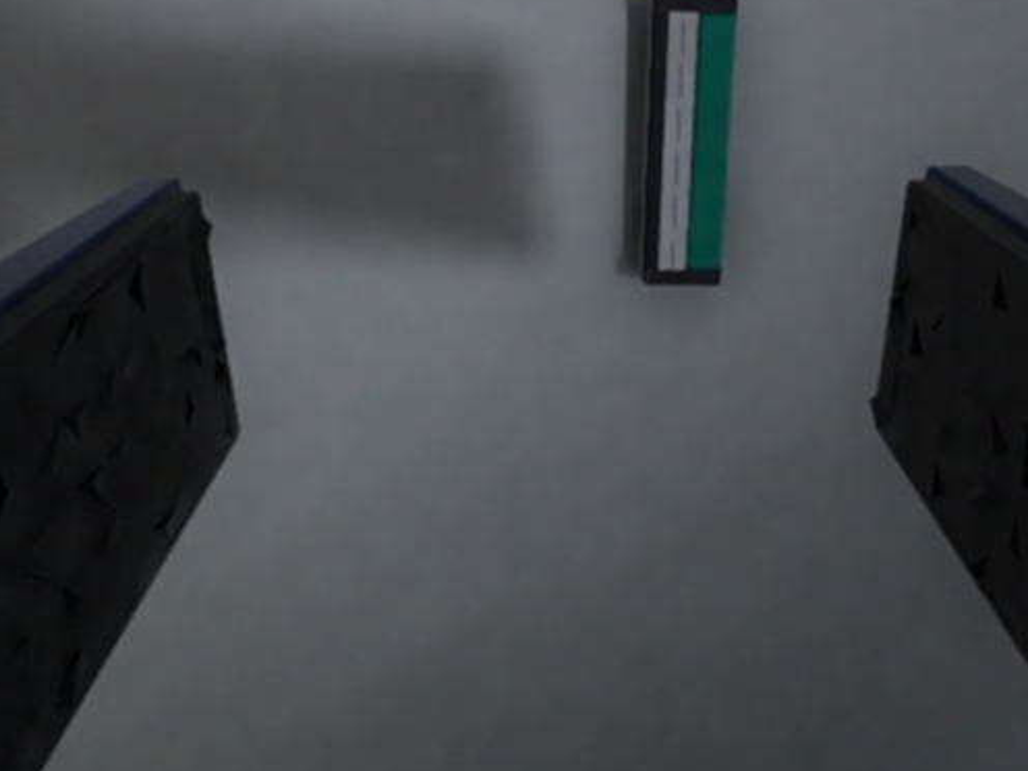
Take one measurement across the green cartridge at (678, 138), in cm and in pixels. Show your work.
True size ~ 1.1 cm
Edge pixels: (645, 137), (729, 140)
Apparent size = sqrt((729 - 645)**2 + (140 - 137)**2) = 84 px
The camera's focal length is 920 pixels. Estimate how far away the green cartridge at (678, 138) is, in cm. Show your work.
Distance = focal length * true size / apparent size = 920 * 1.1 / 84 = 12.0 cm
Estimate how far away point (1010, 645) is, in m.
0.15
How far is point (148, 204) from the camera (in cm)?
7.6
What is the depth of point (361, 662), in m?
0.15
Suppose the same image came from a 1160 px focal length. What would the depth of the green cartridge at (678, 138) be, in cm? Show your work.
Distance = focal length * true size / apparent size = 1160 * 1.1 / 84 = 15.2 cm
